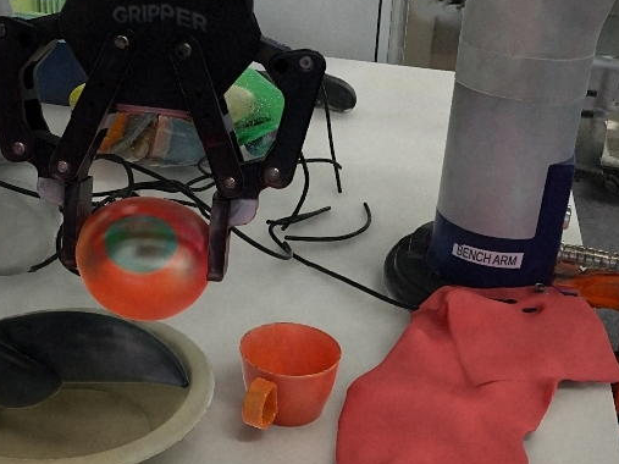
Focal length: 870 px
Depth of the red shirt located at (414, 436) from the viewer?
Answer: ~48.7 cm
Between the red shirt located at (414, 436) and the black cable located at (193, 197), how far is it?
Answer: ~25.4 cm
Please tell me the depth of the small orange toy cup located at (274, 358) as seen from the camera.
Answer: ~53.5 cm
Which is farther out, the point at (374, 230) or the black cable located at (193, 197)?
Answer: the point at (374, 230)
Tell me the distance from the viewpoint to the point at (177, 420).
Answer: ~44.1 cm
I'd like the distance from the camera to the point at (242, 148).
Answer: ~95.4 cm
